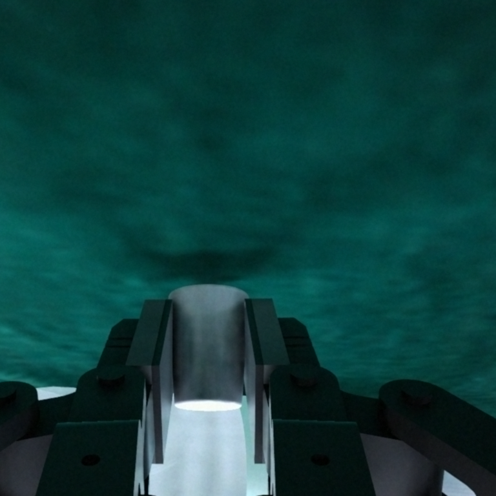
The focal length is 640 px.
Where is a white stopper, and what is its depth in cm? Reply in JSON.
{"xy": [204, 347], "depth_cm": 14.5}
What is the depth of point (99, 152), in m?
0.117
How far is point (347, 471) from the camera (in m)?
0.081
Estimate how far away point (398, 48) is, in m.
0.092
